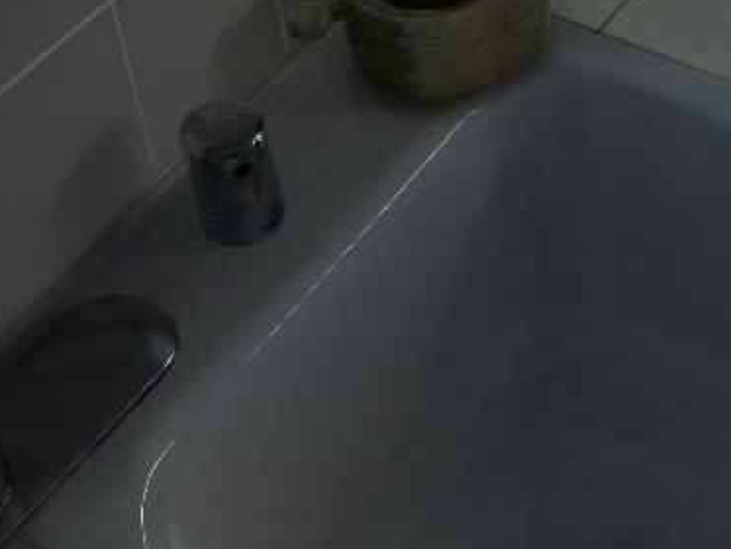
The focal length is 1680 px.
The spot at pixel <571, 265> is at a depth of 102 cm.
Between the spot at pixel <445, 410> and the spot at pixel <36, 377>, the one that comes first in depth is the spot at pixel <36, 377>.
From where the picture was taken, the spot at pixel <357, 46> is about 90 cm away.
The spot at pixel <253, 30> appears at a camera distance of 91 cm.
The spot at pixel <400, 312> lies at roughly 91 cm from the camera.
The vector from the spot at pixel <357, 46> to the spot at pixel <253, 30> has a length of 6 cm.
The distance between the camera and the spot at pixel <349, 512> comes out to 94 cm.
